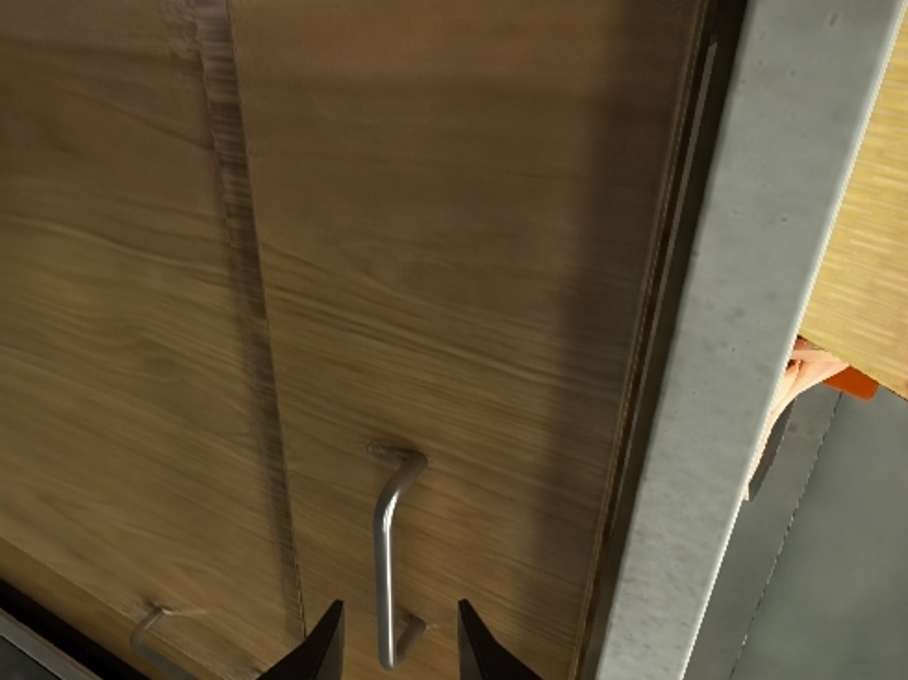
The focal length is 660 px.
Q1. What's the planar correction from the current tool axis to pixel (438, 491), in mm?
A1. 14 millimetres to the right, then 18 millimetres up

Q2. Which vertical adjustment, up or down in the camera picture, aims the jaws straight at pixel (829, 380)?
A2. up

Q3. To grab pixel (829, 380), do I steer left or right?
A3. right

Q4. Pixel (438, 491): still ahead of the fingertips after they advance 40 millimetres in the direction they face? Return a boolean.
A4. true

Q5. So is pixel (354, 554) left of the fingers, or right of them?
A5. left

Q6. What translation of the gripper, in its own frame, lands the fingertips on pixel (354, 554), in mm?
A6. 24 millimetres to the left, then 23 millimetres down, then 133 millimetres forward

